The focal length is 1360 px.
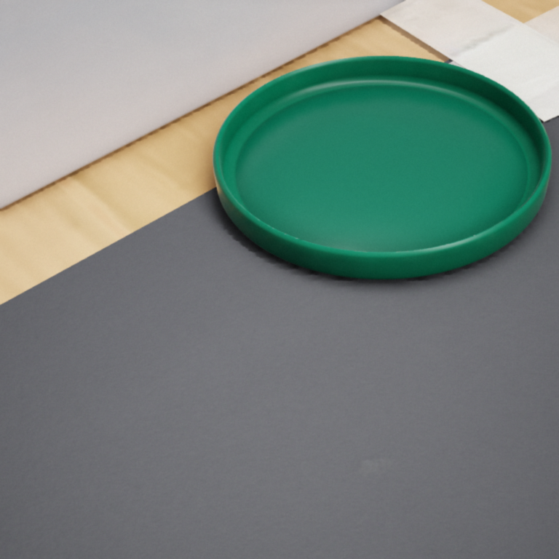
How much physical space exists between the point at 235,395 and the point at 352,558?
51mm

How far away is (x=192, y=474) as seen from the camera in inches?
11.16

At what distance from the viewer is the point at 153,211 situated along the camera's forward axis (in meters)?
0.353

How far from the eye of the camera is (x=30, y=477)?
0.934ft

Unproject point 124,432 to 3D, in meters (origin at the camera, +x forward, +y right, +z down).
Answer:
(0.293, -0.034, 0.033)

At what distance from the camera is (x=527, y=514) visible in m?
0.272

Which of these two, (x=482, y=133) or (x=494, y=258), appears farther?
(x=482, y=133)

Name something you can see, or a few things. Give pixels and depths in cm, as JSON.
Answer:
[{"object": "green lid", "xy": [338, 164], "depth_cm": 35.3}]

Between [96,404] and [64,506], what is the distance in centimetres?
2.9

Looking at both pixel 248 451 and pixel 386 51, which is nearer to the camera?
pixel 248 451

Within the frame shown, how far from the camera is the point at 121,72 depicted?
35.8cm

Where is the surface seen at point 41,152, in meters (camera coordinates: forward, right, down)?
(0.354, -0.062, -0.033)

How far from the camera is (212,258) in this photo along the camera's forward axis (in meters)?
0.335

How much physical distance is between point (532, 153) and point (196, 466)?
133 millimetres

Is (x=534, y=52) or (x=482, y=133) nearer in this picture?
(x=482, y=133)

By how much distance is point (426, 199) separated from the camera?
1.119ft

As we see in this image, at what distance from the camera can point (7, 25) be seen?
1.069 ft
